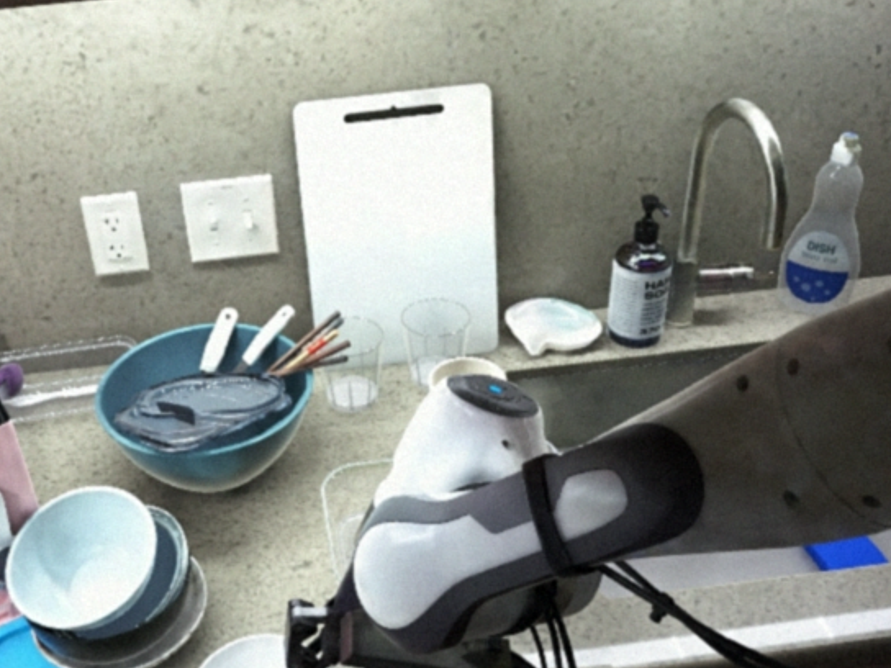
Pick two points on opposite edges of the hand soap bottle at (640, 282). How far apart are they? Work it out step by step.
Real span ≈ 21.6 cm
Opposite edges: (633, 348), (650, 194)
Apparent span = sqrt((650 - 633)^2 + (348 - 194)^2) = 155 px
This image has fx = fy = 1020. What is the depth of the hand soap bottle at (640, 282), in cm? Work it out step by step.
Depth = focal length * real span / apparent span = 1020 * 21.6 / 155 = 142.1 cm
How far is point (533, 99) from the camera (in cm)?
129.6
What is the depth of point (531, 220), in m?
1.39
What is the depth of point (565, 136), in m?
1.33
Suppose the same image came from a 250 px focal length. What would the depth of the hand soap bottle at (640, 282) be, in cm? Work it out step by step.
Depth = focal length * real span / apparent span = 250 * 21.6 / 155 = 34.8 cm
